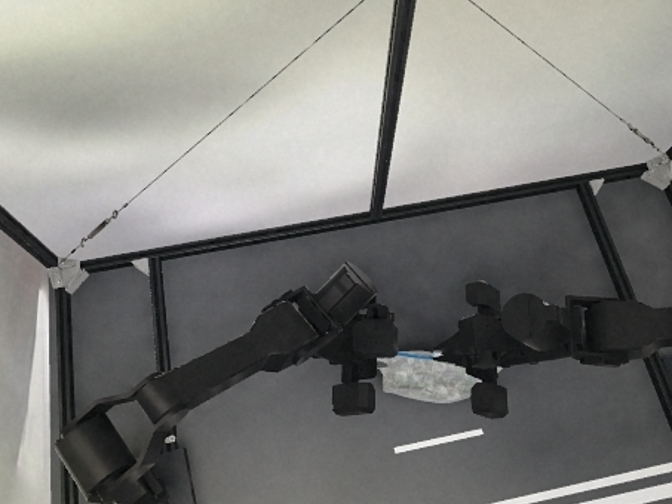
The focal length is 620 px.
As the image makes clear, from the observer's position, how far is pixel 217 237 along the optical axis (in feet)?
3.758

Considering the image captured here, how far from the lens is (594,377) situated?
1068mm

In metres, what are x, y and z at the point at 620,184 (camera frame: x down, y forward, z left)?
(-0.132, 1.215, -0.556)

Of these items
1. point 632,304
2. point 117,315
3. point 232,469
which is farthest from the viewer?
point 117,315

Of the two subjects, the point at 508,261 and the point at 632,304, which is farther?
the point at 508,261

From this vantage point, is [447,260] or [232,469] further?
[447,260]

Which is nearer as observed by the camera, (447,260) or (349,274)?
(349,274)

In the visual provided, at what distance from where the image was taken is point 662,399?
3.440ft

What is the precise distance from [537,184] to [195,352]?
71.1cm

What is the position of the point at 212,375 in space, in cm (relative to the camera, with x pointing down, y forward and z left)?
(13.2, 65.7, 13.1)

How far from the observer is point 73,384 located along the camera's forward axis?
1.055 m

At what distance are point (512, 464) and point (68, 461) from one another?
69.8cm

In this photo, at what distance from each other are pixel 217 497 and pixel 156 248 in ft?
1.469

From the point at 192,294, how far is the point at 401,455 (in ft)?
1.515

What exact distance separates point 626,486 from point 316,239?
26.13 inches

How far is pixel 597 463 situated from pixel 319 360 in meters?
0.482

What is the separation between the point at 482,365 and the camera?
0.792 metres

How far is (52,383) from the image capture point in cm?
106.1

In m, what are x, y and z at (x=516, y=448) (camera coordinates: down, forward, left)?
(0.323, 1.022, -0.297)

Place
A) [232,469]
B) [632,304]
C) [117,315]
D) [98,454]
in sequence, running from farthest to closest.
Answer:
[117,315], [232,469], [632,304], [98,454]

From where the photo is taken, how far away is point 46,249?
3.452 feet

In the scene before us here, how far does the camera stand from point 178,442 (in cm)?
102.4

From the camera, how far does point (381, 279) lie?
113.7cm
